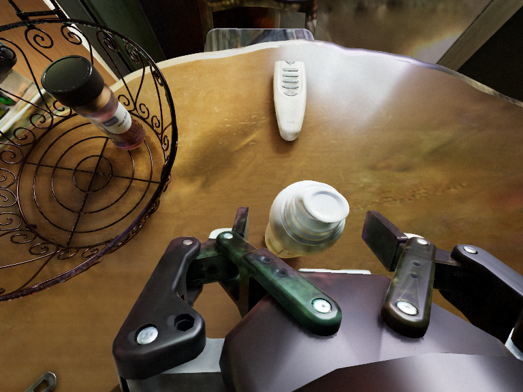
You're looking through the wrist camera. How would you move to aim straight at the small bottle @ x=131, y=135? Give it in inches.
left 8.1 / up 1.5
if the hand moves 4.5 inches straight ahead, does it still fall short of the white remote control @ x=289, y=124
yes
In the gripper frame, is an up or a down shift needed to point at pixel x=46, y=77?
up
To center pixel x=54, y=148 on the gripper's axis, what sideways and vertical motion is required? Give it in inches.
left 13.6 / up 0.6
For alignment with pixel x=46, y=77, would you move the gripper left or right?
left
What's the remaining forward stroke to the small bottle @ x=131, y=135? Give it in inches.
6.5
